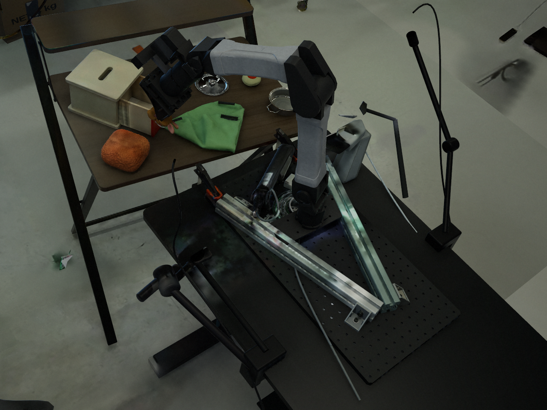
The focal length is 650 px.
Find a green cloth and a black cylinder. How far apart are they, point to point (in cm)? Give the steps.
Green cloth: at (212, 132), depth: about 174.7 cm
Black cylinder: at (283, 154), depth: about 166.8 cm
Difference across the image: about 20.3 cm
Depth difference = 174.7 - 166.8 = 7.9 cm
Total distance = sqrt(difference across the image^2 + depth difference^2) = sqrt(20.3^2 + 7.9^2) = 21.8 cm
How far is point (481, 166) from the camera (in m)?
2.884
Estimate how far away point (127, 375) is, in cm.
204.6
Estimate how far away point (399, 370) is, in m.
1.400
